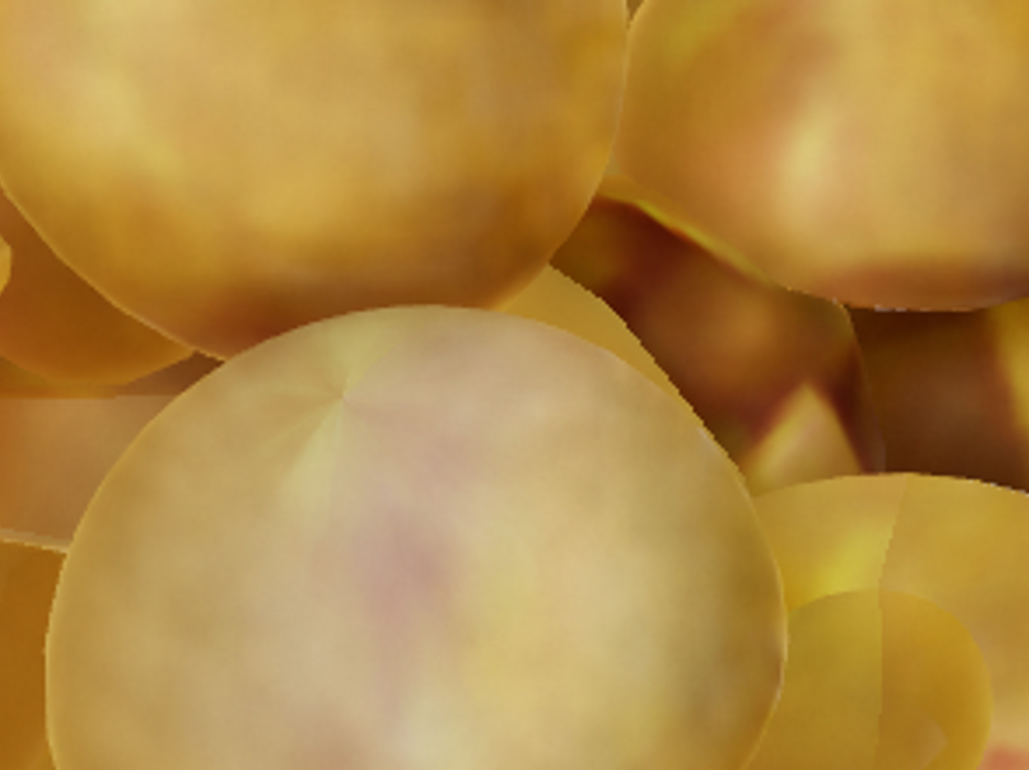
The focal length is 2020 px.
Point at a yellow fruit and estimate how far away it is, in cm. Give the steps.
Position in the image: (400, 621)
Endpoints: (52, 751), (755, 517)
Apparent size = √((755 − 52)² + (751 − 517)²) = 741 px
True size ≈ 5.9 cm
Depth = focal length × true size ÷ apparent size = 2020 × 5.9 ÷ 741 = 16.1 cm
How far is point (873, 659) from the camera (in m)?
0.182
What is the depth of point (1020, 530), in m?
0.181
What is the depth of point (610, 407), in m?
0.164
